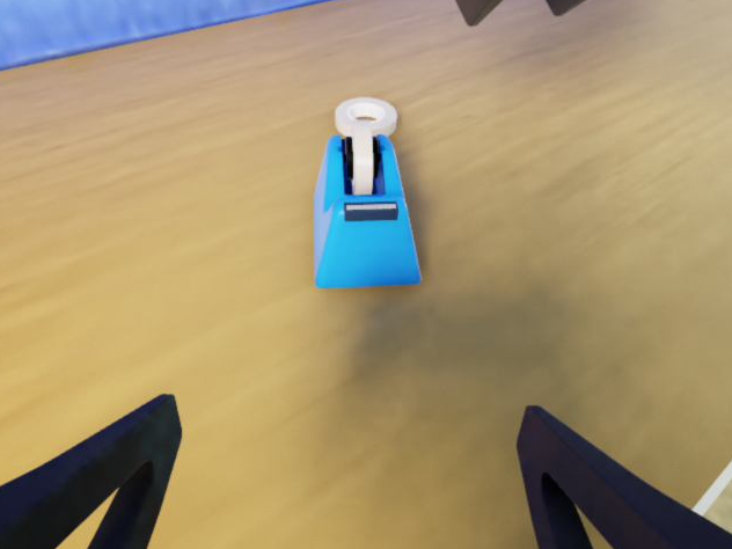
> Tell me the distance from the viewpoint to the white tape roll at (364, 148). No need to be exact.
The depth is 24 cm.
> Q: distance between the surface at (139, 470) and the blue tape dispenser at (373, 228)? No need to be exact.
About 15 cm.
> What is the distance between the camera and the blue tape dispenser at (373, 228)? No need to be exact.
It's about 22 cm away.
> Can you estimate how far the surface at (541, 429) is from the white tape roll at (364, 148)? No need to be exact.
roughly 18 cm
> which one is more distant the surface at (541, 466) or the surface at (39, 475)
I'd go with the surface at (541, 466).
